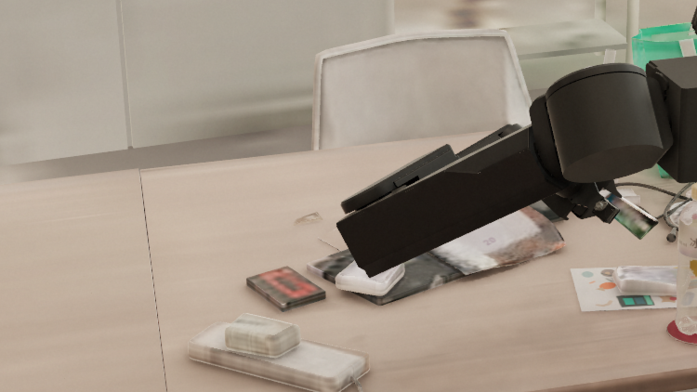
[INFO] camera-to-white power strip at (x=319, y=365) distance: 2.67 meters
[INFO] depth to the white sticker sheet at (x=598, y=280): 2.95 meters
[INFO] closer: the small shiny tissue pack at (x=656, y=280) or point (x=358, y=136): the small shiny tissue pack at (x=656, y=280)
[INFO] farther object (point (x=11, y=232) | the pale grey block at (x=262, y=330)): point (x=11, y=232)
